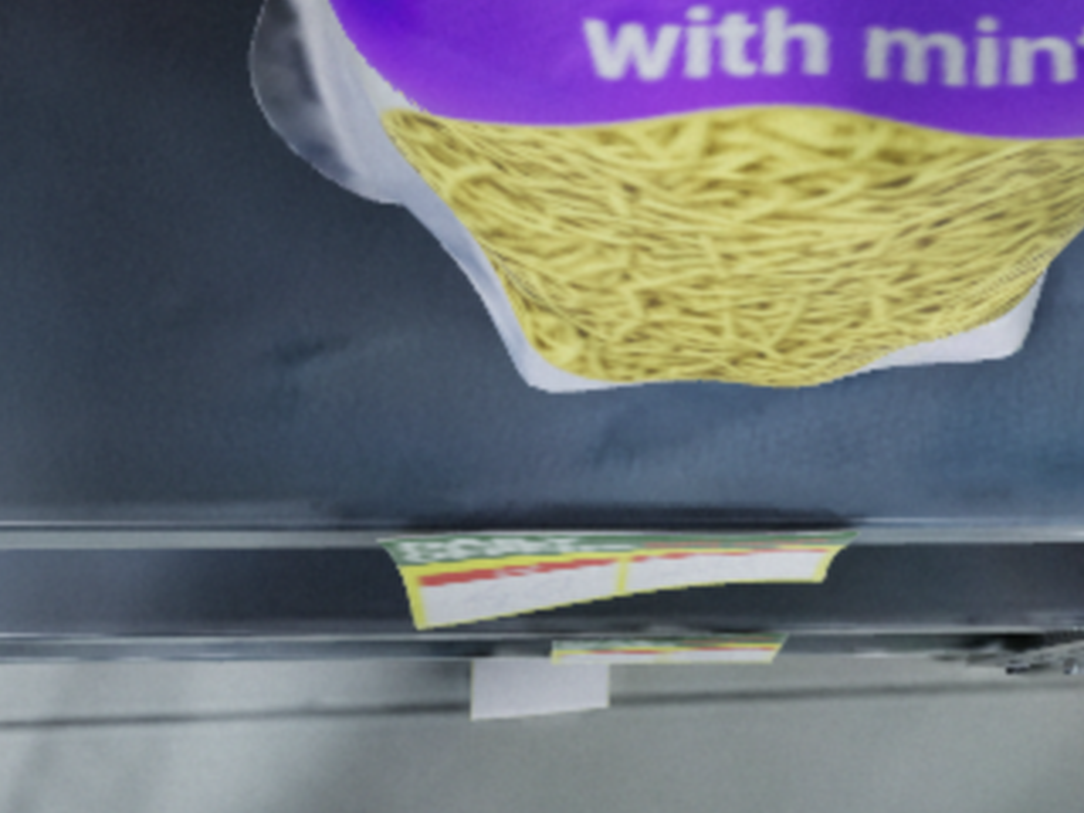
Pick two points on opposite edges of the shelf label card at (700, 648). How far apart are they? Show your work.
Physical size ≈ 10.0 cm
Endpoints: (552, 654), (782, 645)
Apparent size = √((782 − 552)² + (654 − 645)²) = 230 px
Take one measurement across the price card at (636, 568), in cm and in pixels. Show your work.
Physical size ≈ 9.4 cm
Endpoints: (406, 583), (832, 556)
Apparent size = √((832 − 406)² + (583 − 556)²) = 427 px
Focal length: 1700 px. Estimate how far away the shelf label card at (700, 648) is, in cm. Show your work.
Depth = focal length × physical size / apparent size = 1700 × 10.0 / 230 = 73.9 cm
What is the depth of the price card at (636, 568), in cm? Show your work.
Depth = focal length × physical size / apparent size = 1700 × 9.4 / 427 = 37.4 cm
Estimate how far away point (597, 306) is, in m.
0.286
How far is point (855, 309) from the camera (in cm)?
28.9
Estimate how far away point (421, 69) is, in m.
0.227
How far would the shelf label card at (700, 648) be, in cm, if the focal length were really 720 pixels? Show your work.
Depth = focal length × physical size / apparent size = 720 × 10.0 / 230 = 31.3 cm
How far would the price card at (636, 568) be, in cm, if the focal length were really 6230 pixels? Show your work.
Depth = focal length × physical size / apparent size = 6230 × 9.4 / 427 = 137.1 cm
